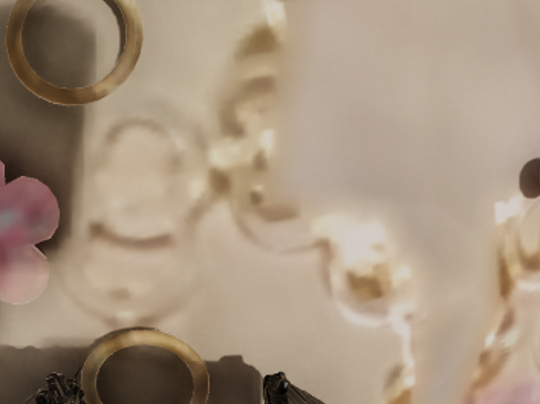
What distance is there between the spot at pixel x=97, y=208 and the spot at pixel x=537, y=147 in centimetres? Digits only. 8.6
How far is the spot at pixel x=13, y=20 from me, looking through this camera in centimetres? Digits only. 7.2
In this picture, how far from the camera is the spot at pixel x=439, y=346 in centimetres? Digits only. 10.2
Can you tell if the spot at pixel x=302, y=273 is more than 17 cm away from the camera? (yes/no) no
Depth to the spot at pixel x=97, y=208, please. Report lengths in centimetres. Digits only. 8.4
What's the spatial distance between the spot at pixel x=302, y=273 and the spot at pixel x=439, y=346 in centimetres? Digits only. 3.5
camera to the spot at pixel x=167, y=152 distance pls
Report lengths in centimetres. Digits only. 8.4
how about the spot at pixel x=537, y=147, is it farther than 20 cm from the camera
(yes/no) no
